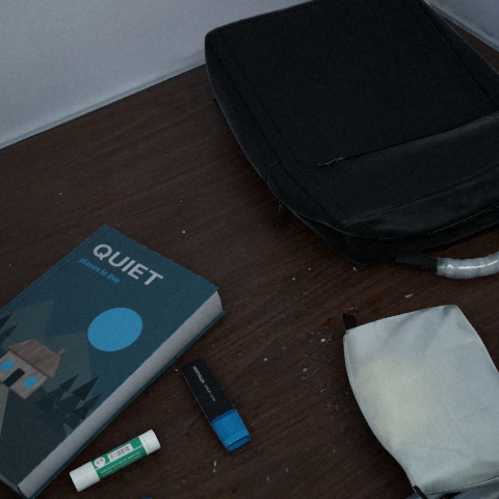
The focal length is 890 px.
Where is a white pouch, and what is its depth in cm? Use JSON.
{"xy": [451, 417], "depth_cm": 76.2}
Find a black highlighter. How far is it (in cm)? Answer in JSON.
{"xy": [213, 390], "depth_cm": 85.3}
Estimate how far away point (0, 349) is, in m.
0.884
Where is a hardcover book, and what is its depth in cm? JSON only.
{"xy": [74, 318], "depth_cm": 90.3}
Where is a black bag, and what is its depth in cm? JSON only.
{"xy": [375, 104], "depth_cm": 103.5}
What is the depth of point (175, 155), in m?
1.131
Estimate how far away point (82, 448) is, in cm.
83.2
